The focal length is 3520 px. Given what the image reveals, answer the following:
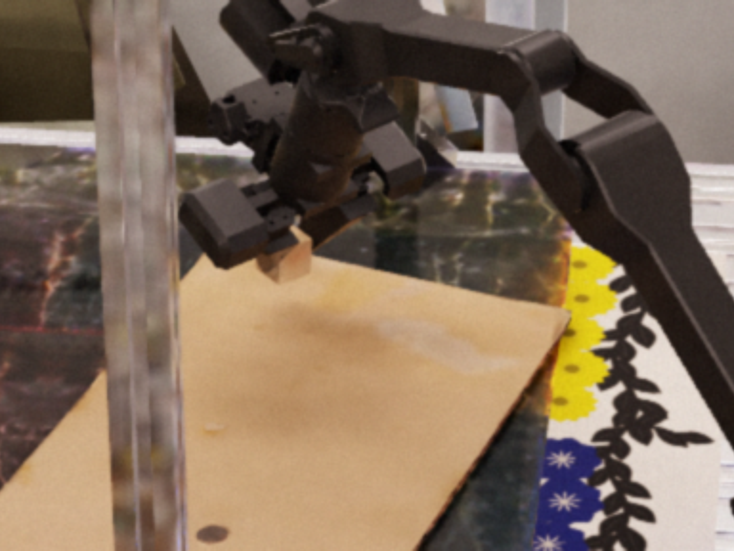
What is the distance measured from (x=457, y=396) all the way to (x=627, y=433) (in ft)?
0.41

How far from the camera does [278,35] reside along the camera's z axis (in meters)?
2.43

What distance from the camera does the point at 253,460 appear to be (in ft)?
8.06

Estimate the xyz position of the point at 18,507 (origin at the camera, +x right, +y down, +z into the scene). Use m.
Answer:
(-0.239, 0.159, 2.410)

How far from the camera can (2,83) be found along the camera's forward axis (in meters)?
3.65

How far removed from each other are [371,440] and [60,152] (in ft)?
1.59

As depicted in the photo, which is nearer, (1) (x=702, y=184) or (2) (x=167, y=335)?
(2) (x=167, y=335)

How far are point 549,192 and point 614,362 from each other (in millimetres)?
359

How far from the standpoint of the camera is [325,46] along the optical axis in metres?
2.39

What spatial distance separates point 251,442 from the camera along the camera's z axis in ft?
8.12

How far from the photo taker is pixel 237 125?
2.52 meters

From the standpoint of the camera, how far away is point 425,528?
2388 millimetres

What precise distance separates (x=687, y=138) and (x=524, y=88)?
1750 mm

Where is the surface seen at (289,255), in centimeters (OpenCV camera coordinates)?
(-5.7, -1.5, 259.0)

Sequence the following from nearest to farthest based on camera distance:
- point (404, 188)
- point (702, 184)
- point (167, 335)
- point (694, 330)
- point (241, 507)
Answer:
point (167, 335) → point (694, 330) → point (241, 507) → point (404, 188) → point (702, 184)

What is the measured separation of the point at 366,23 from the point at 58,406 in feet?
1.24

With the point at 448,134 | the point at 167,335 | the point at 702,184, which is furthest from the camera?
the point at 448,134

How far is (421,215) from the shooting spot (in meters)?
2.75

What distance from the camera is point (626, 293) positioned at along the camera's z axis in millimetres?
2655

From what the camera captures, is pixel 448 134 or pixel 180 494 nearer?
pixel 180 494

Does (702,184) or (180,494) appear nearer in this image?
(180,494)

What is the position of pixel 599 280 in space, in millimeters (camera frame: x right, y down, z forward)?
(176, 4, 2671)

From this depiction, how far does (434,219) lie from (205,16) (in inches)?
50.33
